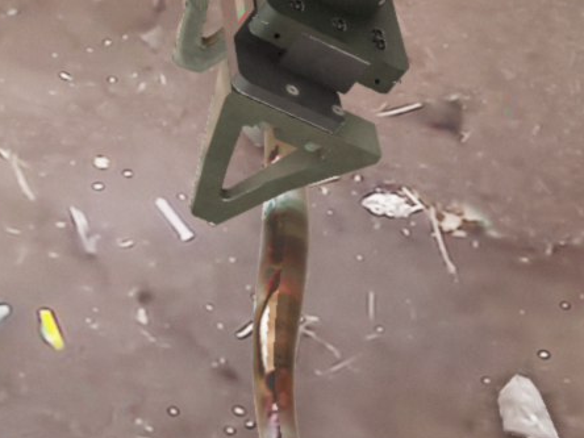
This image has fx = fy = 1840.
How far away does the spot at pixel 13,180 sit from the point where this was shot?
Looks like 119.9 centimeters.
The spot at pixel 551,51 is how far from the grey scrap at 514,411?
Close to 36.6 centimeters.
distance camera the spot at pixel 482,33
It's about 137.8 centimeters away.
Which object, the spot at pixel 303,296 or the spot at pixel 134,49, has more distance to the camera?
Probably the spot at pixel 134,49.
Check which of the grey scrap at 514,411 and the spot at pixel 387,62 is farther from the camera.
It's the grey scrap at 514,411.
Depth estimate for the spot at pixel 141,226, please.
Looks like 118.9 centimeters.
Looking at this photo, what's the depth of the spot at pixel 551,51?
Roughly 136.8 centimeters from the viewpoint.
